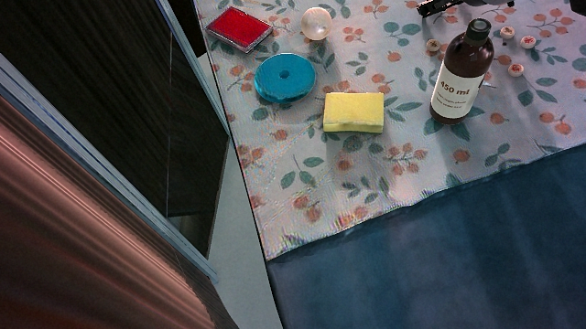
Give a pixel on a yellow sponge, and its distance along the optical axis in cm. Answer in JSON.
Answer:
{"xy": [362, 111], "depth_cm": 66.8}

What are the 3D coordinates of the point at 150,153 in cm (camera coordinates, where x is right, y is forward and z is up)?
(-31.8, 87.9, 2.6)

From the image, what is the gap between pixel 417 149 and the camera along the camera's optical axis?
655 millimetres

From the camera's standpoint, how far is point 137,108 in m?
0.829

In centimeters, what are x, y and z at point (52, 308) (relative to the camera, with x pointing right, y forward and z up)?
(-12.8, 21.0, -7.7)

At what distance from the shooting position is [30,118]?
1.670 feet

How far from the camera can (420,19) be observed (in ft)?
2.605

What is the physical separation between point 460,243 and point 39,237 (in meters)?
0.523

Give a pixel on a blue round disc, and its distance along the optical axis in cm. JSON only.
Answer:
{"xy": [290, 84], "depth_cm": 73.2}

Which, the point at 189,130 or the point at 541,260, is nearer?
the point at 541,260

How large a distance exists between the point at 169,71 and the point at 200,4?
0.195 m

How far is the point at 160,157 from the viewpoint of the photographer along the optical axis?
92.8 centimetres

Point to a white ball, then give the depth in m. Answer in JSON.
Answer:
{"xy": [315, 21], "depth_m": 0.749}

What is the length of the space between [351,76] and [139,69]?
452 millimetres

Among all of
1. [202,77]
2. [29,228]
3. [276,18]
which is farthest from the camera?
[202,77]

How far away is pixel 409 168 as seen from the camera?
63.9 centimetres

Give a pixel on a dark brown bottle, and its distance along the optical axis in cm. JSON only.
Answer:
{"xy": [462, 68], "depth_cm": 54.7}

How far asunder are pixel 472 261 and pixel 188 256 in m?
0.720

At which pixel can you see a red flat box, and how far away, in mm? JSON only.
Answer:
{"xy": [244, 34], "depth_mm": 812}

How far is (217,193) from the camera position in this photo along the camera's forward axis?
133.4cm

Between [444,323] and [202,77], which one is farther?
[202,77]

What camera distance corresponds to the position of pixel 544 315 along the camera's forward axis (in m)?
0.515
